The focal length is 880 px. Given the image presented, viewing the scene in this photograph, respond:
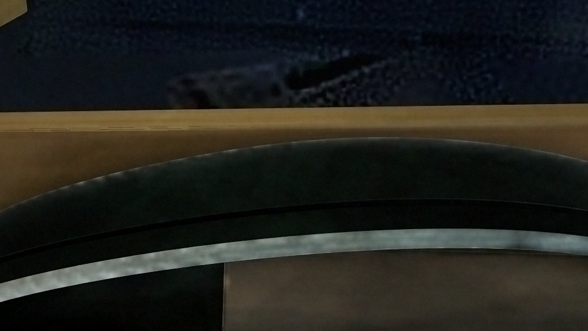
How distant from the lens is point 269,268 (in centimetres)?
14.3

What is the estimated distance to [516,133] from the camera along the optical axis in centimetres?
16.9

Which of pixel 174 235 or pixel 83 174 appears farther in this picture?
pixel 83 174

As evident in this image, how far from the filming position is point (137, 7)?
2.318ft

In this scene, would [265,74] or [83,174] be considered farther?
[265,74]

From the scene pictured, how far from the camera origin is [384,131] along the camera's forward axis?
0.559ft

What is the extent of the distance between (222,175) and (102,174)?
5.3cm

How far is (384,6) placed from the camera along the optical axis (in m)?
0.69

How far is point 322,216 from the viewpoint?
0.12 m

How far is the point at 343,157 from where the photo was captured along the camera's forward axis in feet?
0.43

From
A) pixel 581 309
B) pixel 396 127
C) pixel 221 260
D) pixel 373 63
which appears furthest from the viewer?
pixel 373 63

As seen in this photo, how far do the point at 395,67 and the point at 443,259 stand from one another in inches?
22.73

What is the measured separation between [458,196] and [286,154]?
0.03 meters

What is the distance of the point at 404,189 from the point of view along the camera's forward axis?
12.5 cm

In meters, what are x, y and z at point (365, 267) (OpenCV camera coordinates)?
(0.012, 0.017, 0.143)

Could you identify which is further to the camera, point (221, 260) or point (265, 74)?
point (265, 74)

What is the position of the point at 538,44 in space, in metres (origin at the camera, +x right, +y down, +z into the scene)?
(0.193, -0.095, 0.697)

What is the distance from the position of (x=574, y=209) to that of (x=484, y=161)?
0.57 inches

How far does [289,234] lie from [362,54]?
1.962 feet

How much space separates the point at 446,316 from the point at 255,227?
0.129 feet

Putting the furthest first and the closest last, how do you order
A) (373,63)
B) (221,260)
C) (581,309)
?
(373,63), (581,309), (221,260)

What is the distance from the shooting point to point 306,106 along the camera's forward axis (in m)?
0.72

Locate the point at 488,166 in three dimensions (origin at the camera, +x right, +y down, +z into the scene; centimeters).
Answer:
(2.9, 0.0, 13.0)
